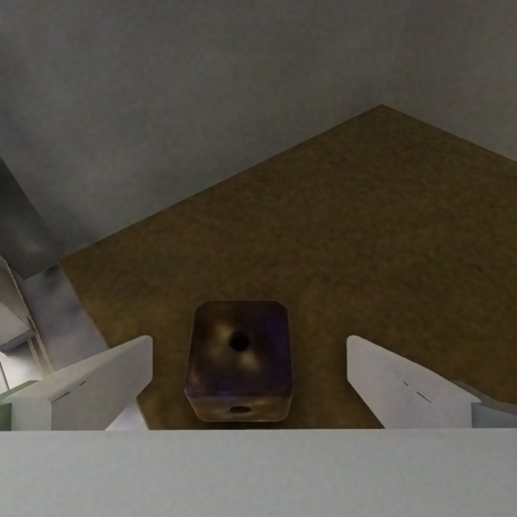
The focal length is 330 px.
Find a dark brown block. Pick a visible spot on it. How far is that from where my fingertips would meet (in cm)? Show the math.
Where the fingertips would meet: at (249, 358), depth ≈ 13.7 cm
Dark brown block: at (236, 373), depth ≈ 11.0 cm
Ahead = object depth - fingertip depth = 11.0 - 13.7 = -2.7 cm
Right of the fingertips ≈ -0.4 cm
Down from the fingertips ≈ -0.3 cm
Distance = √(ahead² + right² + down²) = √((-2.7)² + (-0.4)² + (-0.3)²) = 2.7 cm
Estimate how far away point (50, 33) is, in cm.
12.9
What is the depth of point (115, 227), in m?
0.20
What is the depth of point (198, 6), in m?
0.16
